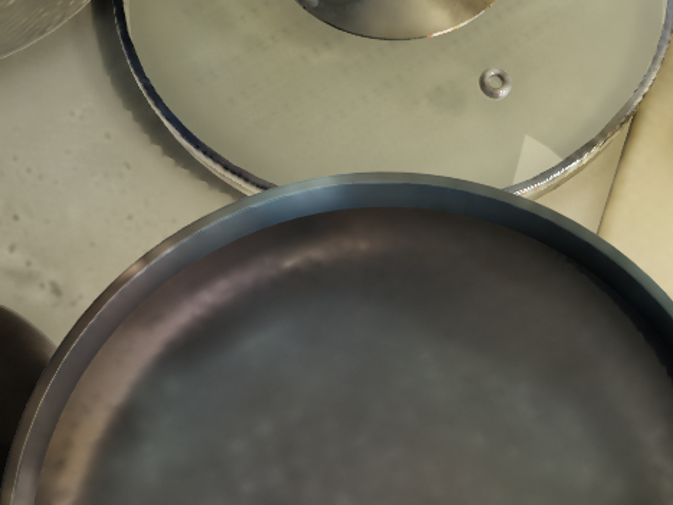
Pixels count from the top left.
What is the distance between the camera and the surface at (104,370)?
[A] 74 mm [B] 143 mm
B
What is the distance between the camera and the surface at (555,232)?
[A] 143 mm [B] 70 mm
A
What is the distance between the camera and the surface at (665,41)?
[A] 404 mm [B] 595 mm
A
